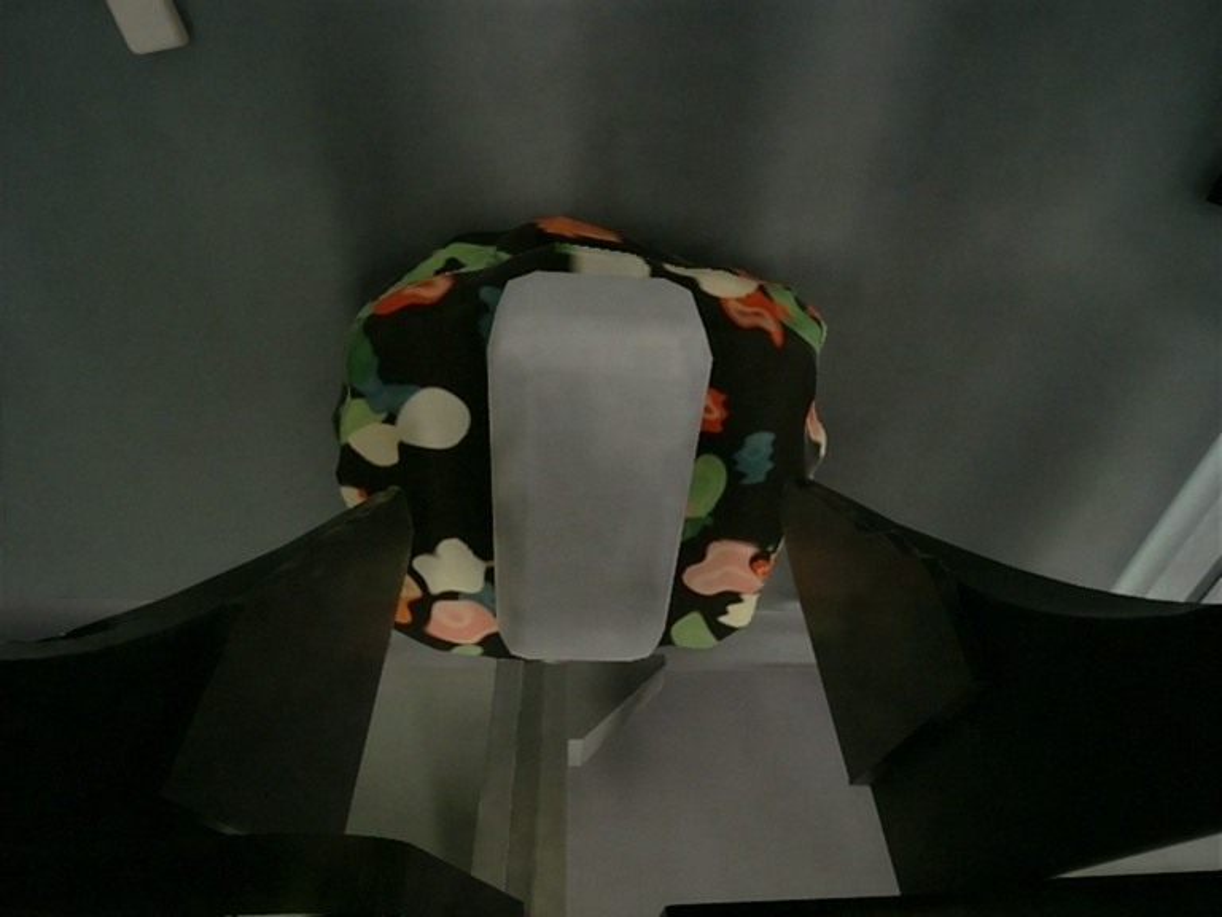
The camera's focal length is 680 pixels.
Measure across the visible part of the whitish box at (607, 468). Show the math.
True size ~ 3.8 cm
Edges: (491, 462), (692, 474)
Size in the image = sqrt((692 - 491)**2 + (474 - 462)**2) = 201 px
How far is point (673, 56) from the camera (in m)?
0.161
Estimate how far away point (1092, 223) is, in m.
0.188
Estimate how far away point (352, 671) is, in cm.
12.0
